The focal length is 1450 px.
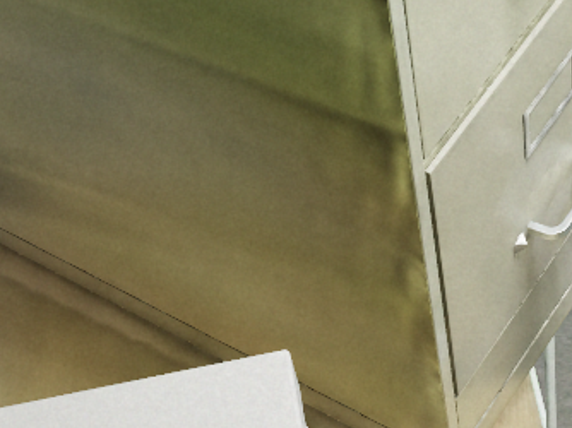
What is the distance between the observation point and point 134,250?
1412mm

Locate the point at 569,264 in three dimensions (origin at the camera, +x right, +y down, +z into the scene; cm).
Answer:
(27.1, 4.8, 139.5)

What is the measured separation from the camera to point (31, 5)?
1168mm

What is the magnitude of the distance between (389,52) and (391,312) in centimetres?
31.9

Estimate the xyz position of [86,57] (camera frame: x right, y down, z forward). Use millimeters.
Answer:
(-163, -128, 1176)

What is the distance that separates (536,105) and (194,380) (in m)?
0.587

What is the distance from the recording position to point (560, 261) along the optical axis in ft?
4.487

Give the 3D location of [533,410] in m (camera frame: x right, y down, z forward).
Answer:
(0.236, 0.187, 1.390)

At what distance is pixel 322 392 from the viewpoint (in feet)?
4.559

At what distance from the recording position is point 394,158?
3.321ft

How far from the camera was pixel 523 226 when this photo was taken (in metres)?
1.240

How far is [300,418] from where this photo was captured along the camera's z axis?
63.0cm

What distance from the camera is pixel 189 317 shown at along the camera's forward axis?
1.453 metres

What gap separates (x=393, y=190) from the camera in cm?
104.5
